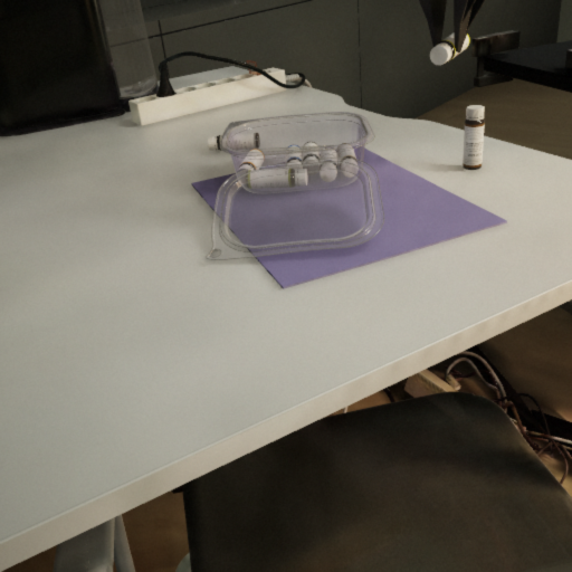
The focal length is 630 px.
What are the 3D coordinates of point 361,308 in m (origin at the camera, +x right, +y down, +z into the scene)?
(0.066, 0.020, 0.549)

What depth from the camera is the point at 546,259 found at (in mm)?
594

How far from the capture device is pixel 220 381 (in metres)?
0.48

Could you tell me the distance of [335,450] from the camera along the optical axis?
79.2cm

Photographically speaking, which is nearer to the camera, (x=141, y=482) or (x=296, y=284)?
(x=141, y=482)

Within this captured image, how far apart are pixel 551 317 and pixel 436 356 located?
56.92 inches

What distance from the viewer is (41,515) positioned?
38.1 centimetres

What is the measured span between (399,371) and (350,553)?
27.3cm

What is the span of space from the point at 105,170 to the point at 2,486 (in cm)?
63.2

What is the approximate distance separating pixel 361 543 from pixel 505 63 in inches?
35.73

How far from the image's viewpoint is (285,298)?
0.58 m

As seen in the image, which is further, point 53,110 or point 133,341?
point 53,110

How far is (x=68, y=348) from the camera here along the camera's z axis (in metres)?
0.54

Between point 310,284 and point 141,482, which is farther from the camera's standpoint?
point 310,284

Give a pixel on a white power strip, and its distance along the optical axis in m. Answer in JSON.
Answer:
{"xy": [245, 89], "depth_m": 1.244}

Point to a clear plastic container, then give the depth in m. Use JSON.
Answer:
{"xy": [274, 189], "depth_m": 0.718}

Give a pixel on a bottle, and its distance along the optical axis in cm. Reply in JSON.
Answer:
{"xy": [472, 146], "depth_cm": 79.5}

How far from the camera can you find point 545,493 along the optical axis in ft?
2.31

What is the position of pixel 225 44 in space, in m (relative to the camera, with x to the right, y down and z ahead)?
(-0.233, -0.924, 2.409)

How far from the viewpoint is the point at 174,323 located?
1.827ft
